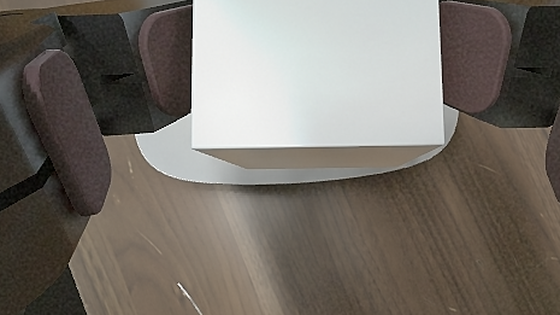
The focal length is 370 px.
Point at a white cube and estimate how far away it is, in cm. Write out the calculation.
Location: (275, 63)
Endpoints: (192, 40), (439, 36)
Size in pixels = √((439 − 192)² + (40 − 36)²) = 247 px
Physical size ≈ 6.5 cm
Depth = focal length × physical size / size in pixels = 370 × 6.5 / 247 = 9.7 cm
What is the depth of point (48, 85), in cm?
6.1
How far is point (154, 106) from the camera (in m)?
0.108
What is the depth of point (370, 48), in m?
0.098
